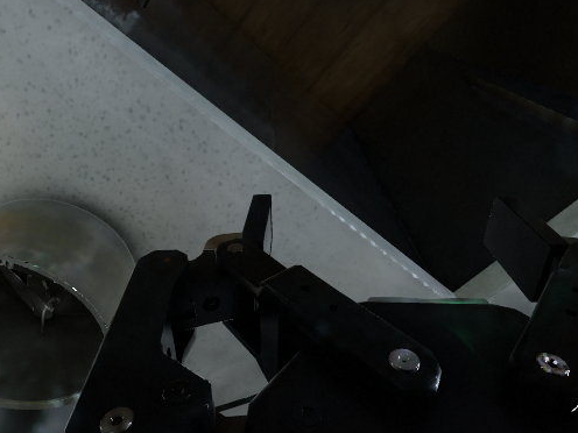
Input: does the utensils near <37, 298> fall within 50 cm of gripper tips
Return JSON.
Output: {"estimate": true}
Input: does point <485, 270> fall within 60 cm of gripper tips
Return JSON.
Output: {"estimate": true}
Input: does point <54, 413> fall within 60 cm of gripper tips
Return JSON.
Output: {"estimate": true}
